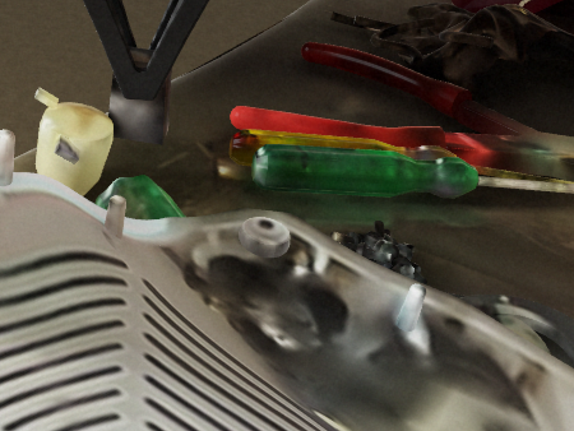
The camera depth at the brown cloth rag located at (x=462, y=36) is 61 centimetres.
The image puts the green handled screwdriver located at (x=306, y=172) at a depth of 46 centimetres.
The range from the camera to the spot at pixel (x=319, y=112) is 57 centimetres.
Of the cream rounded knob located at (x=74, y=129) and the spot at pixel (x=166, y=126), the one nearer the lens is the cream rounded knob located at (x=74, y=129).
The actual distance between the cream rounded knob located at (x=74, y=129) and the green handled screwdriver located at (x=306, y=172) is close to 11 centimetres.
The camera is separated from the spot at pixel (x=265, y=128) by 51 centimetres.
